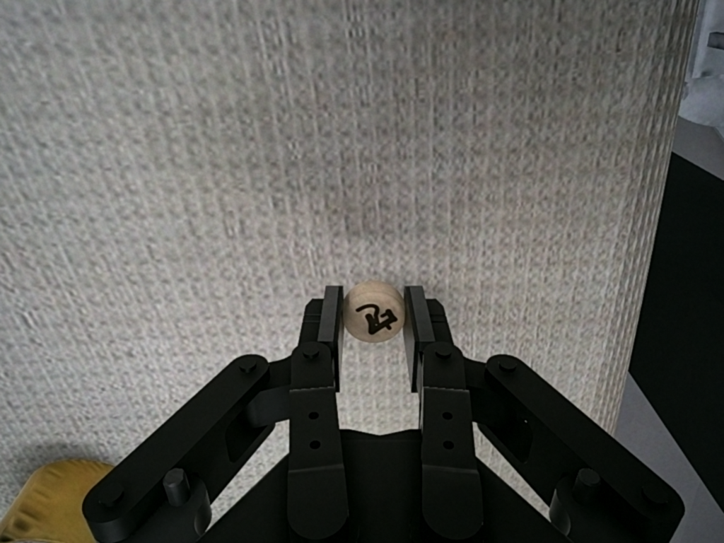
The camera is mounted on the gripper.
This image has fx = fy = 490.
Of the two, the spot at pixel (368, 482) and the spot at pixel (258, 438), which is closest to the camera? Answer in JSON.
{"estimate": "spot at pixel (368, 482)"}
How far off is the spot at pixel (649, 493) from whoever took this picture (millimetres)? Answer in JSON.
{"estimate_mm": 106}
What's the depth of the spot at pixel (273, 396) in this frame (millimetres)? Answer in JSON.
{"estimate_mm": 145}
Camera distance of the spot at pixel (279, 365) (millimetres)? Answer in JSON.
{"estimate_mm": 152}
Distance to the spot at pixel (695, 409) exceeds distance to the spot at pixel (413, 475) by how much (millimetres)? Answer in JSON.
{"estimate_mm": 278}
Say how far the spot at pixel (649, 493) is from the spot at pixel (258, 438). Report lengths in millimetres. Answer in JSON.
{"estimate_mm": 102}
